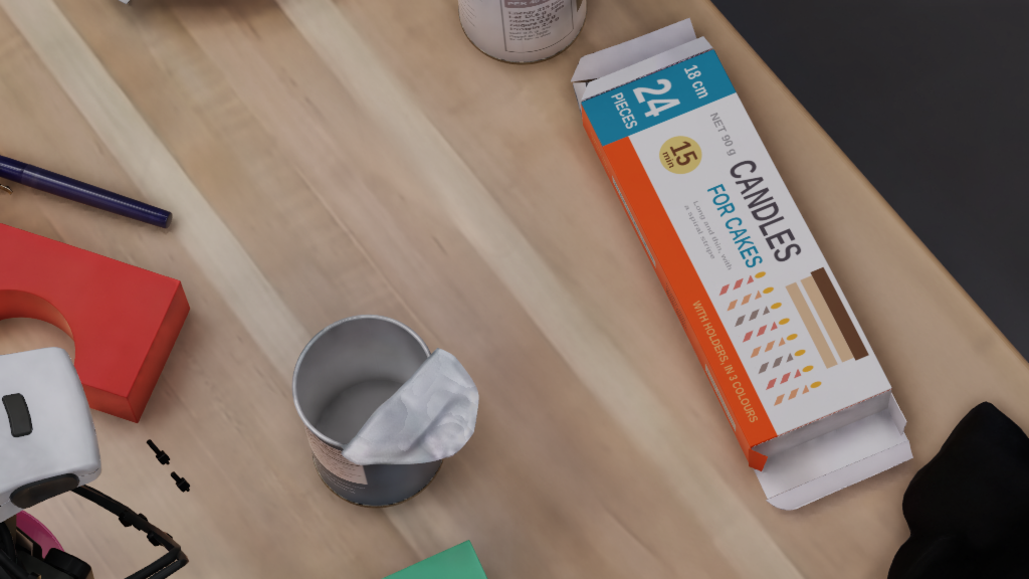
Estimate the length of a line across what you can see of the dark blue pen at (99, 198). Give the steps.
Physical span ≈ 9.1 cm
Endpoints: (23, 173), (170, 222)
Span in pixels = √((170 - 23)² + (222 - 173)²) = 155 px
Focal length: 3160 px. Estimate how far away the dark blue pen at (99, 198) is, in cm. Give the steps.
Depth = focal length × physical span / span in pixels = 3160 × 9.1 / 155 = 185.5 cm
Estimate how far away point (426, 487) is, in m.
1.718
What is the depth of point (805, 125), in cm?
179.9
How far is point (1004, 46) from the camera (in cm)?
295.8
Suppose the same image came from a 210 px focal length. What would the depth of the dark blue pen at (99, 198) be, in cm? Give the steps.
Depth = focal length × physical span / span in pixels = 210 × 9.1 / 155 = 12.3 cm
